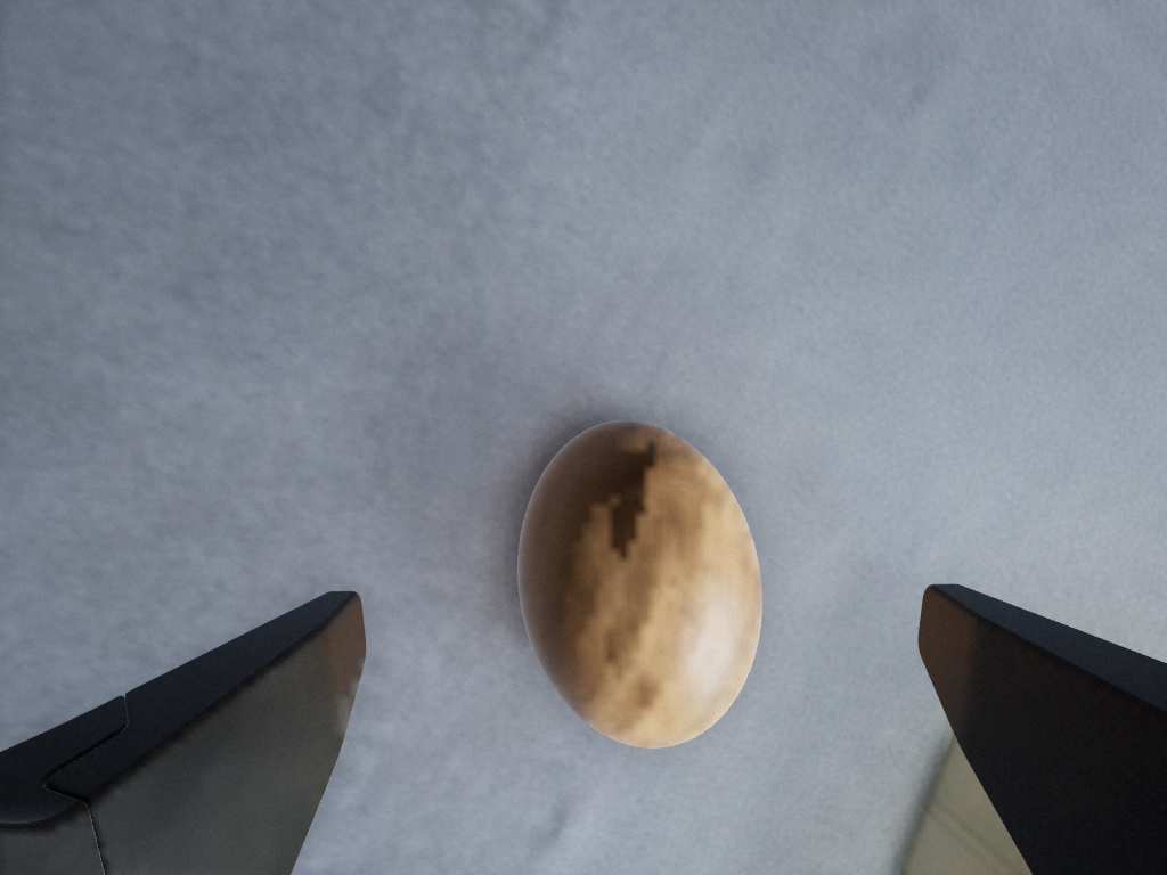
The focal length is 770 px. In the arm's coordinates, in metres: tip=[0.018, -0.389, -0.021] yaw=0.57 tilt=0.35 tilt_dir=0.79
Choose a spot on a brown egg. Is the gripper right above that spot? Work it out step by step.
Brown egg: pixel (639, 512)
Where the gripper would land: (608, 589)
Offset right in the image: about 0.006 m
Offset up in the image: about 0.011 m
Image right, in the arm's axes = (cos(yaw), sin(yaw)) = (cos(0.57), sin(0.57)) = (0.842, 0.540)
Image up, in the arm's axes = (-sin(yaw), cos(yaw)) = (-0.540, 0.842)
Move = offset right * image right + offset up * image up = 0.006 * (0.842, 0.540) + 0.011 * (-0.540, 0.842) = (-0.001, 0.013) m
Goal = tip + move = (0.018, -0.389) + (-0.001, 0.013) = (0.017, -0.376) m
Distance to move = sqrt((-0.001)^2 + 0.013^2) = 0.013 m
Lined up (within 0.02 m)? 0.013 < 0.02, so yes
